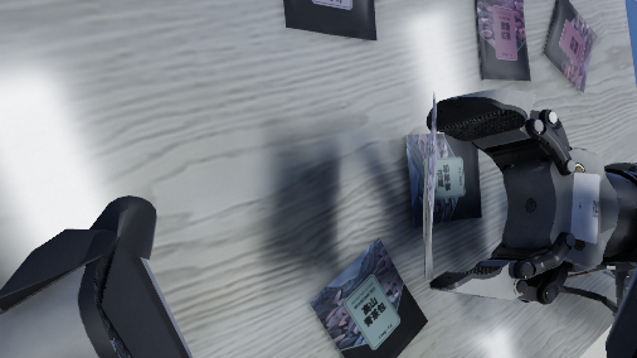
How deep is the green label black packet located at (363, 300) relative to the fingertips, in the gripper's pointing direction?
=> ~0.151 m
Relative distance to fingertips: is the pink label black packet located at (502, 6) or the spot at pixel (271, 160) closer?
=> The spot at pixel (271, 160)
State the lateral offset of the green label black packet located at (363, 300) with respect to the gripper tips.
=> Left by 0.021 m
